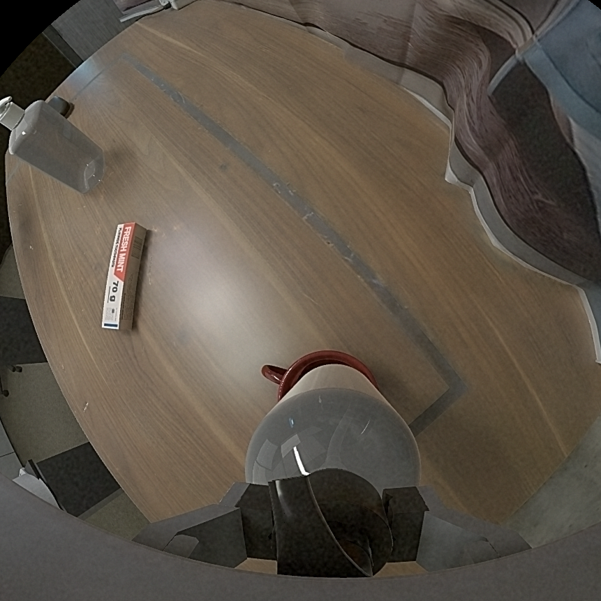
Prompt: For the toothpaste box at <123, 242>, give the up-or-down offset from the gripper's boresight in the wrist image.
[1] up by 184 millimetres [2] down by 184 millimetres
Response: 1

Prompt: Where does the toothpaste box at <123, 242> sit laterally compared with the fingertips?
[1] left by 279 millimetres [2] right by 279 millimetres
Response: 1

Prompt: How far in front of the end effector tip, along its axis, is the toothpaste box at <123, 242>?
[1] 154 millimetres [2] 220 millimetres
Response: 2

